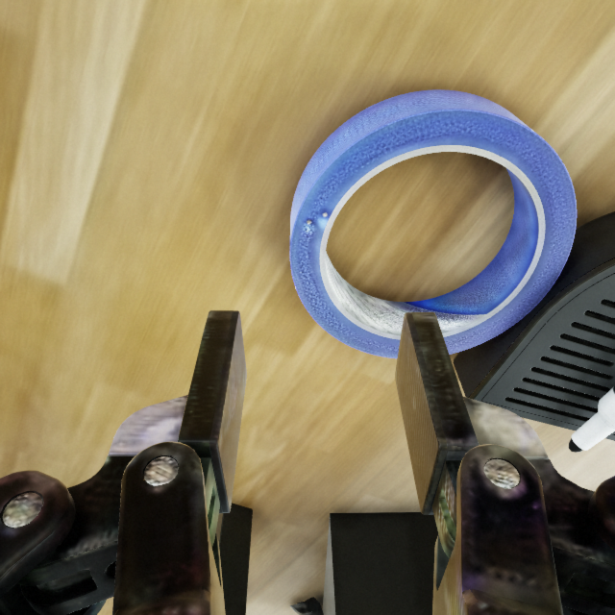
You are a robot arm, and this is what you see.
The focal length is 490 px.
Looking at this photo, what's the depth of the surface at x=488, y=33, in metres?
roughly 0.158 meters
In this picture, how far from the camera is the blue tape roll at x=531, y=248, in metres?
roughly 0.181 meters
What's the range from the camera to the drip tray at x=587, y=299, in metres?
roughly 0.185 meters
Of the two, the surface at x=447, y=223 and the surface at x=529, y=490, which is closest to the camera?
the surface at x=529, y=490
Please tell me the depth of the marker at x=593, y=431 as seen from the camera. (Unit: metres)
roughly 0.214 meters
Find the distance between the surface at x=592, y=239 and the camera. (Unit: metres)
roughly 0.189 meters
how far away is the surface at x=172, y=258 from the camera in this shot
(Unit: metres)
roughly 0.206 meters
